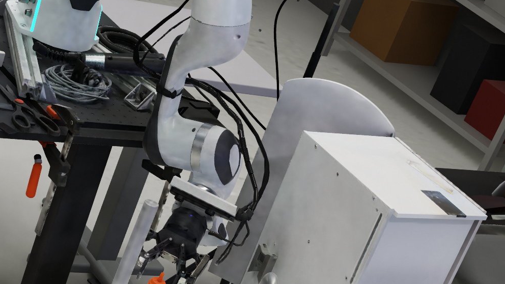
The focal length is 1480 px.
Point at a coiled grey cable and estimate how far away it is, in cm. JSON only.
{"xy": [59, 90], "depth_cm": 290.8}
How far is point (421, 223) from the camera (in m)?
2.777
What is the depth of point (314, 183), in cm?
285.3
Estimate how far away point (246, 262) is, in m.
3.247
